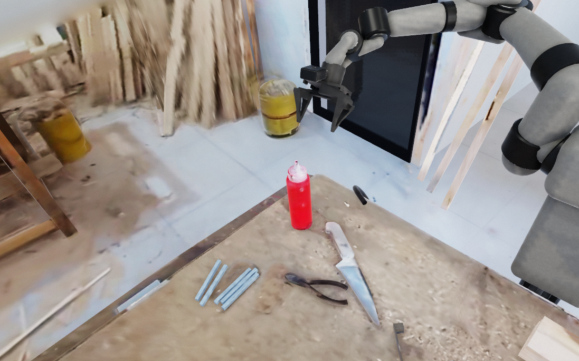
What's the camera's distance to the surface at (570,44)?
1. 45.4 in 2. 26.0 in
2

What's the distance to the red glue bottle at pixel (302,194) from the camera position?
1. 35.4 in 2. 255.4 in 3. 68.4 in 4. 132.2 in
1

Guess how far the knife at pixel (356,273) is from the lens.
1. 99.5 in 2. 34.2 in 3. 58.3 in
2

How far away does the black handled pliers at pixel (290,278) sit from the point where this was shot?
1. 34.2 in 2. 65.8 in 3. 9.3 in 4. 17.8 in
1

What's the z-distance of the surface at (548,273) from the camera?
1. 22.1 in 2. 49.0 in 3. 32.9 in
3

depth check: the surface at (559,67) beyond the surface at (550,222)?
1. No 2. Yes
1

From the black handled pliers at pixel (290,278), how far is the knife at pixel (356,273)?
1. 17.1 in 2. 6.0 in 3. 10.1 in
2

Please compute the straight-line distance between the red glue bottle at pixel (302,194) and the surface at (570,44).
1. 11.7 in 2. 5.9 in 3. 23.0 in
3

